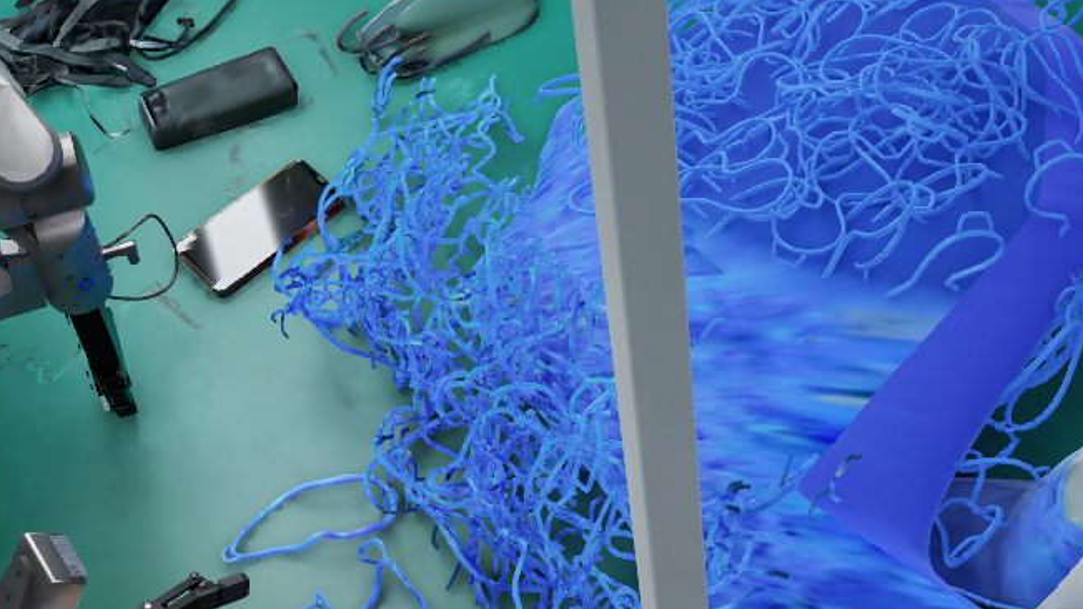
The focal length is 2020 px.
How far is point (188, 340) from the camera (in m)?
1.83
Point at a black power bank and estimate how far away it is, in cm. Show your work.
Position in the image: (225, 99)
Endpoints: (143, 124), (290, 74)
Apparent size = sqrt((290 - 143)^2 + (124 - 74)^2) = 155 px
Actual size ≈ 15.3 cm
Distance from the camera = focal length * actual size / apparent size = 2020 * 15.3 / 155 = 199.4 cm
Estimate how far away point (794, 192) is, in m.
1.58
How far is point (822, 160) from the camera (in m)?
1.65
